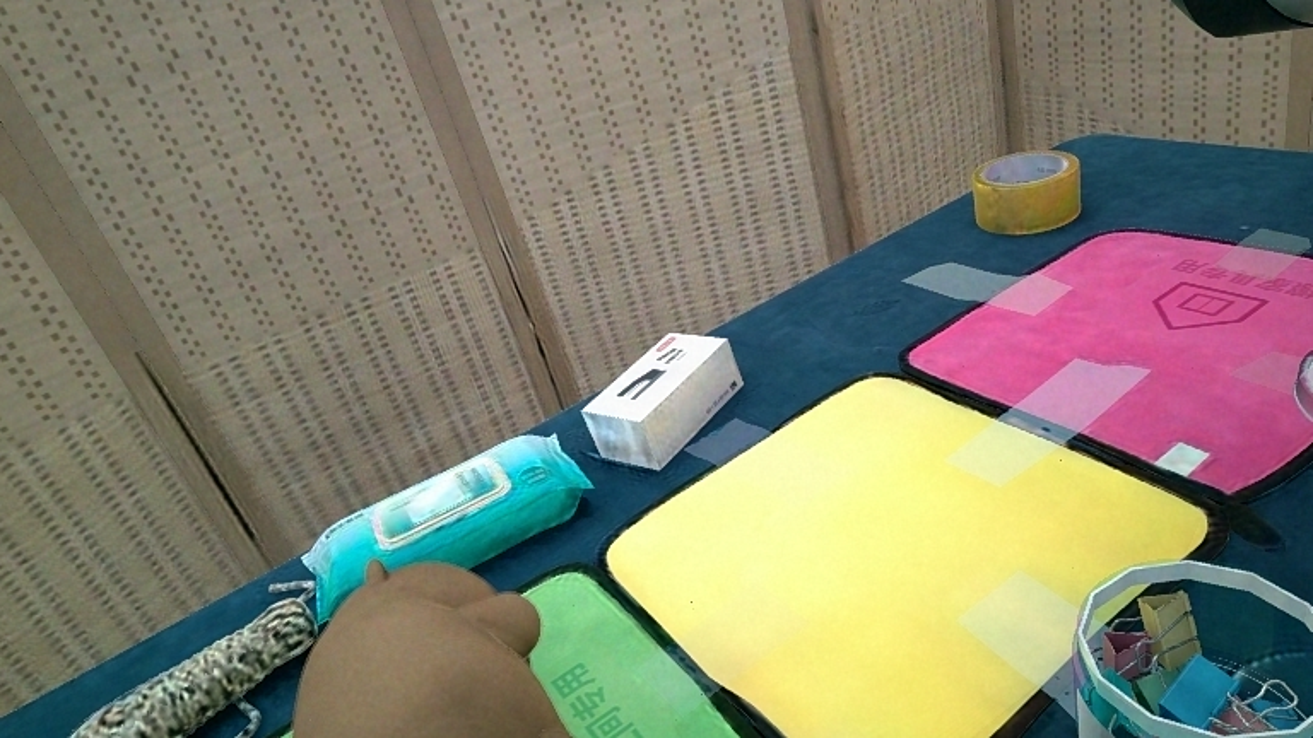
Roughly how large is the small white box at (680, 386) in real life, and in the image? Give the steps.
Physical size ~ 14.5 cm
Edges: (601, 456), (729, 343)
Size in pixels = sqrt((729 - 601)**2 + (456 - 343)**2) = 171 px
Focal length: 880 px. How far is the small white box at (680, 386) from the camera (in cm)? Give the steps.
Distance = focal length * physical size / size in pixels = 880 * 14.5 / 171 = 74.6 cm
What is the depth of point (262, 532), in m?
1.179
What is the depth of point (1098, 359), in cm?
66.1
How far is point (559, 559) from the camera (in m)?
0.631
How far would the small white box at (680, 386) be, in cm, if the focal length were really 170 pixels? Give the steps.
Distance = focal length * physical size / size in pixels = 170 * 14.5 / 171 = 14.4 cm
